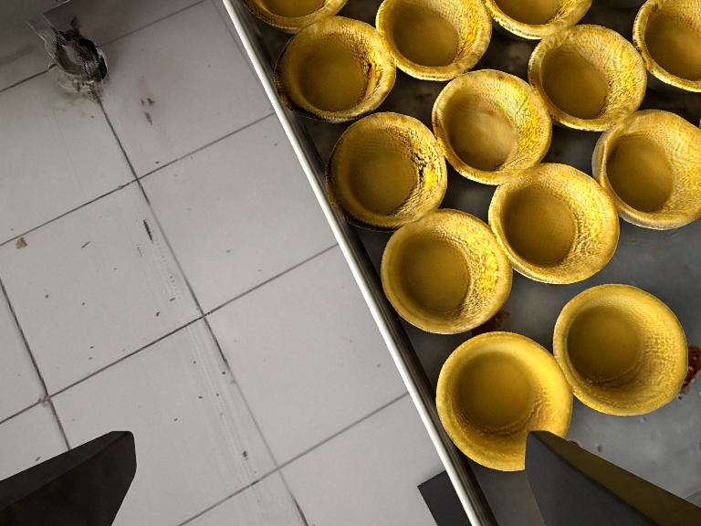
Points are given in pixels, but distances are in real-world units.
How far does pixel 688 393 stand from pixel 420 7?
25.9 cm

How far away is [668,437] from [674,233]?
0.356 feet

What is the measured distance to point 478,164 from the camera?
243 mm

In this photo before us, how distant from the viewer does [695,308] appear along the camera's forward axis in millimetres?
231

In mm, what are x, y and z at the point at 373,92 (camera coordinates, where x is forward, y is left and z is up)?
(236, -13, 94)

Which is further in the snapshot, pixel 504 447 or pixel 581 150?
pixel 581 150

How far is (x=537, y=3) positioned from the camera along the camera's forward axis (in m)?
0.259

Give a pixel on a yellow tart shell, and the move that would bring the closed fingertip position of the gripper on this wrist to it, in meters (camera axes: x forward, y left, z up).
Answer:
[665, 181], offset (0.144, -0.180, 0.088)

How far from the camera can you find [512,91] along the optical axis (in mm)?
236

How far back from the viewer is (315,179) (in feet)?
0.742

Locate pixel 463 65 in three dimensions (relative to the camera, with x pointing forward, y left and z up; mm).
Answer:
(236, -62, 108)

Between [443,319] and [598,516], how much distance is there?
150mm

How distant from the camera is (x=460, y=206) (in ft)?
0.798

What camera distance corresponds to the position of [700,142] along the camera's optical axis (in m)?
0.226

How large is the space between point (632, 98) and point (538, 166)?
0.066m

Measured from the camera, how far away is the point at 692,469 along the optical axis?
21.8 cm

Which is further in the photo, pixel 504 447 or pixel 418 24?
pixel 418 24
